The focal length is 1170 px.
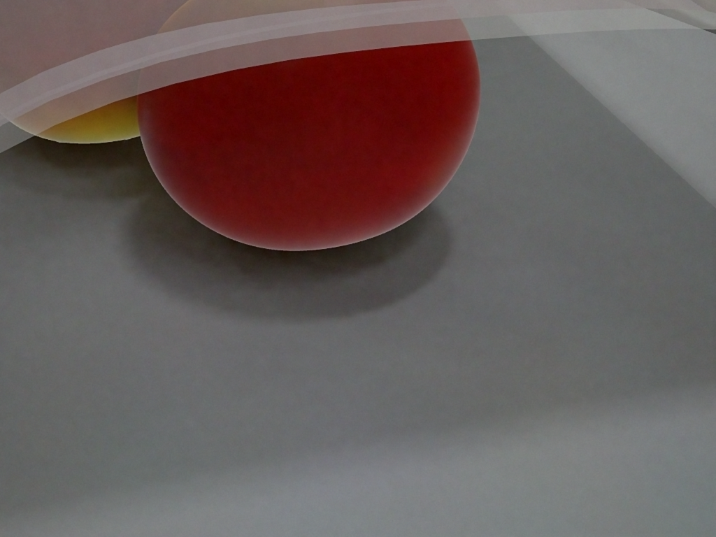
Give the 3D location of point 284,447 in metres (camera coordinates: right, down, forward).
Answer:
(-0.013, 0.033, 0.212)

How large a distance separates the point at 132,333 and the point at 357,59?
0.072m

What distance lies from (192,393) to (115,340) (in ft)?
0.076

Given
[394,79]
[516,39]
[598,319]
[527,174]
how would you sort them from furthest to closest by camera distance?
[516,39]
[527,174]
[598,319]
[394,79]

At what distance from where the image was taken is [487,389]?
229mm

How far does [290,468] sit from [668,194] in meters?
0.140

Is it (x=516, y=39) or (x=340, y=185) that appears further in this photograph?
(x=516, y=39)

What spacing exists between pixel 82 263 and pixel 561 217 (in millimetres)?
115

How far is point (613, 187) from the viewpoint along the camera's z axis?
0.983 ft

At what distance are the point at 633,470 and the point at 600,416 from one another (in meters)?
0.015

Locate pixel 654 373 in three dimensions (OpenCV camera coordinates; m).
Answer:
(0.060, 0.021, 0.237)

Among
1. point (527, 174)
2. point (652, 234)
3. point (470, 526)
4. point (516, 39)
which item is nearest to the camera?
point (470, 526)

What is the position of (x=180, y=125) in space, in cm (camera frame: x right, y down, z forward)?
(-3.6, -2.9, 23.2)

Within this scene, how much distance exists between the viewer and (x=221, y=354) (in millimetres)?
233

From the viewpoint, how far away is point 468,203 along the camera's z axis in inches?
11.37

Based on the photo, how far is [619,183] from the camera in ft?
0.989

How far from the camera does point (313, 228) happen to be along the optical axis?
0.239 metres

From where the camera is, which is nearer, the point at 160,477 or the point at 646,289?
the point at 160,477

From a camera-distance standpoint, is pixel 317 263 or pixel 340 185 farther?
pixel 317 263

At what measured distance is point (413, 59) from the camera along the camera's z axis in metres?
0.228

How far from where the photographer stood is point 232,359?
232 millimetres

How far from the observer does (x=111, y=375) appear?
22.6 centimetres

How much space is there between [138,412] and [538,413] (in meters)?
0.076
